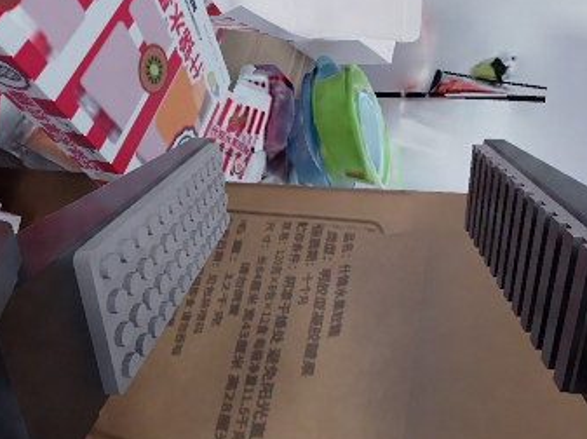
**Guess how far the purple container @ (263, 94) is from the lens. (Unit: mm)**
Around 858 mm

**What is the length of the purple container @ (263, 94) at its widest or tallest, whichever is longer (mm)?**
Around 175 mm

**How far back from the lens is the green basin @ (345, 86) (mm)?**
Around 820 mm

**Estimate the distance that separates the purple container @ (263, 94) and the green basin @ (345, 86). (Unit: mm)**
Around 169 mm

